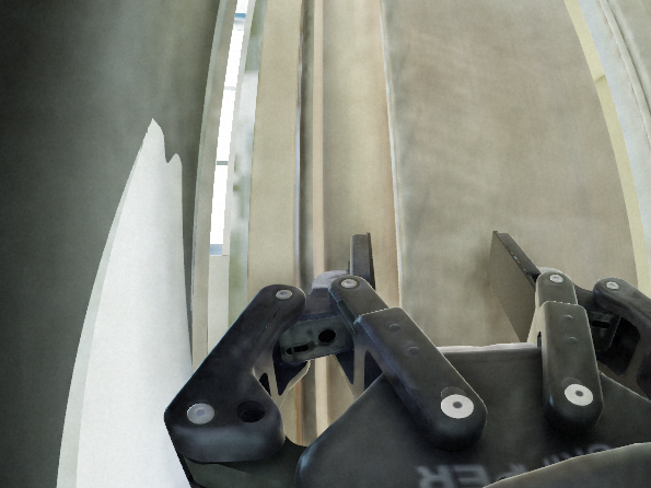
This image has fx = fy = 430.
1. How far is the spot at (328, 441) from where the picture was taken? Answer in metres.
Maybe 0.073 metres.
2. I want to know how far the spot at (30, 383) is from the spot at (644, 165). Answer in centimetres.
Around 39.7 centimetres.
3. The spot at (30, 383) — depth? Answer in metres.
Estimated at 0.179 metres.
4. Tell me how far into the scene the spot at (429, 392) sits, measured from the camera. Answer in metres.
Around 0.074 metres.
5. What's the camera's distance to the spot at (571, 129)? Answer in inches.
Somewhere near 8.6 inches.
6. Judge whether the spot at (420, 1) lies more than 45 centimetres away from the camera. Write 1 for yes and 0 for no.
0
